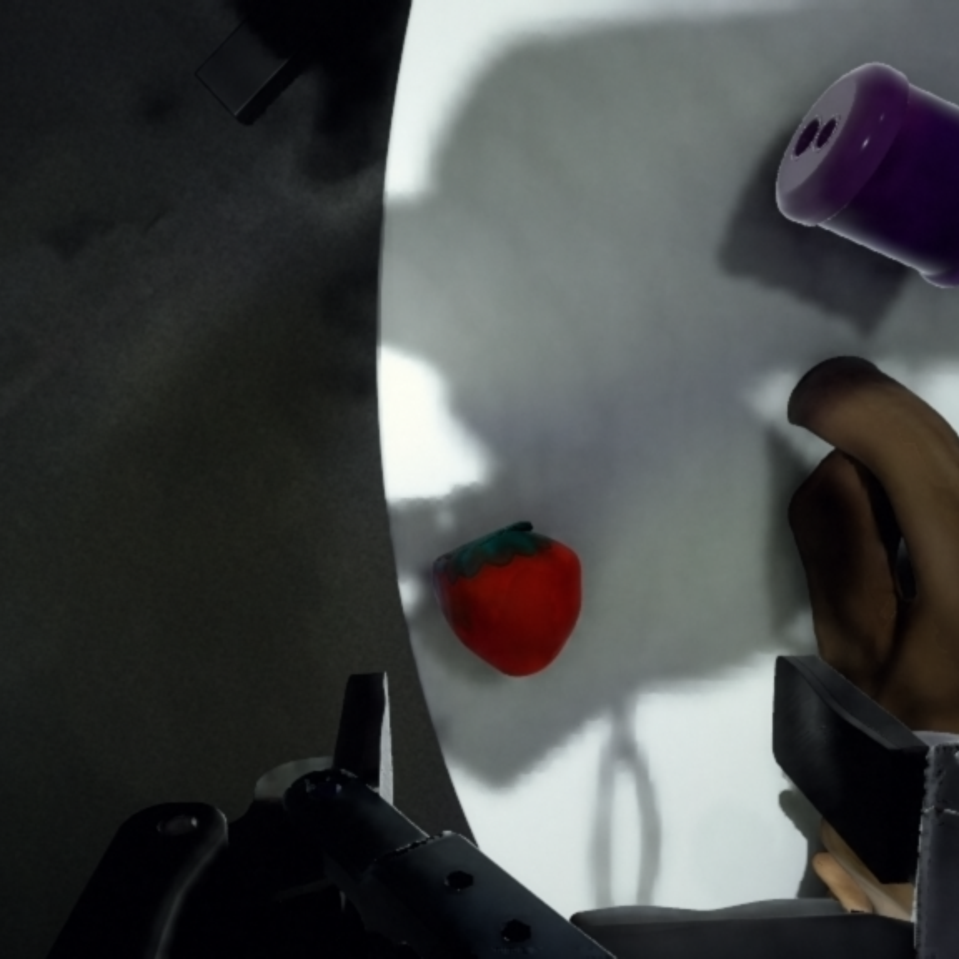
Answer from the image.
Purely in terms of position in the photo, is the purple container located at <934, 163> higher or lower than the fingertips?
higher
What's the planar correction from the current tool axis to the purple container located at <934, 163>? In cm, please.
11 centimetres to the right / 11 centimetres up
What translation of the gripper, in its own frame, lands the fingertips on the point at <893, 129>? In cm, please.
10 centimetres to the right / 12 centimetres up / 9 centimetres forward
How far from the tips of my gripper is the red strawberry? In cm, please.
9 centimetres
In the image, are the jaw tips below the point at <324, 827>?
no
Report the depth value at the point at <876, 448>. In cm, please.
25 centimetres
